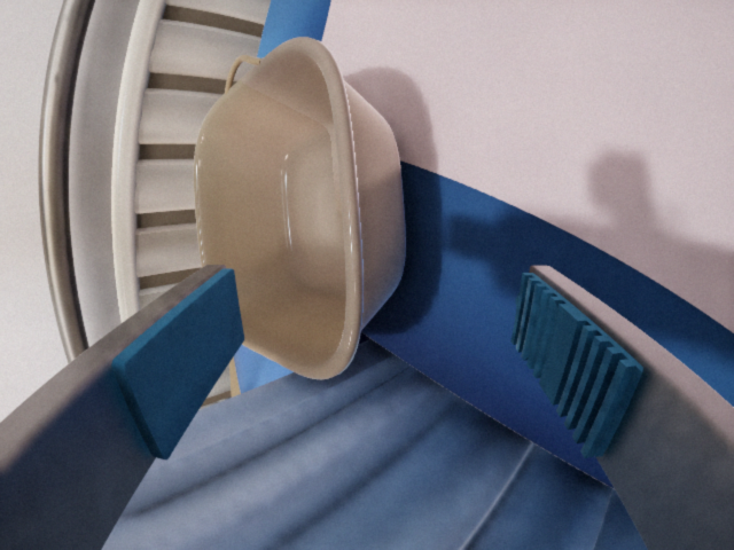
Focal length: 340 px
what is distance of the beige plastic basin at column 323, row 199 to the camera
Answer in m.
0.278 m
Which of these two is further from the camera: the spot at pixel column 688, row 163, the metal pipe at column 59, row 199?
the metal pipe at column 59, row 199
Would the spot at pixel column 436, row 120 be more than 0.08 m from the camera in this shot? Write 1 for yes and 0 for no.
1
distance camera the spot at pixel column 146, row 173
Answer in m.
0.319 m
Which lies at the greater depth: the spot at pixel column 518, row 512 or the spot at pixel column 390, row 368?
the spot at pixel column 390, row 368
Check whether the distance from the camera to the spot at pixel column 499, row 437 is below 0.4 m. Write 1 for yes and 0 for no.
1
